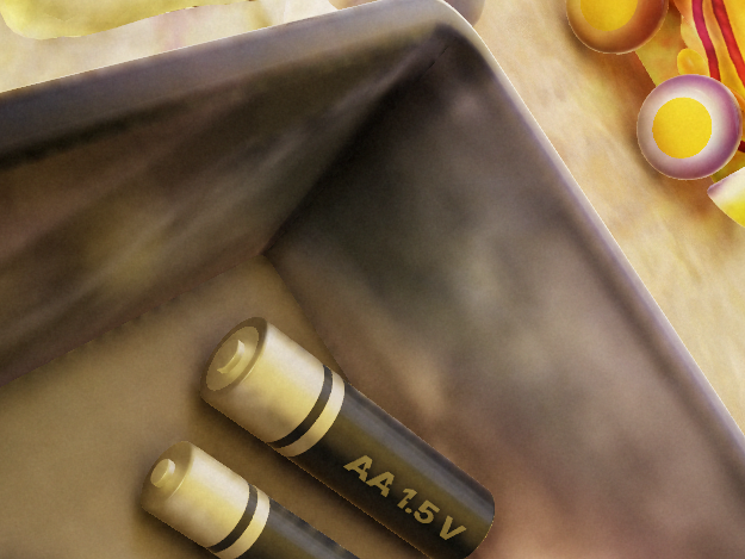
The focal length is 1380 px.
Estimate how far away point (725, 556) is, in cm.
21.7
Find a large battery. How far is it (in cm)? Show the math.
Location: (274, 385)
Edges: (321, 481), (378, 405)
Apparent size = sqrt((378 - 321)^2 + (481 - 405)^2) = 95 px
True size: about 1.4 cm
Distance = focal length * true size / apparent size = 1380 * 1.4 / 95 = 20.3 cm
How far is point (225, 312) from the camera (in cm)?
20.9
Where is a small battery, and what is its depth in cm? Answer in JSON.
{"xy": [198, 489], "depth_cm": 17.2}
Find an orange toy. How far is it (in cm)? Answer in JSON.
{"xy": [739, 7], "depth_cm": 39.8}
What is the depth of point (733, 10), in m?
0.399
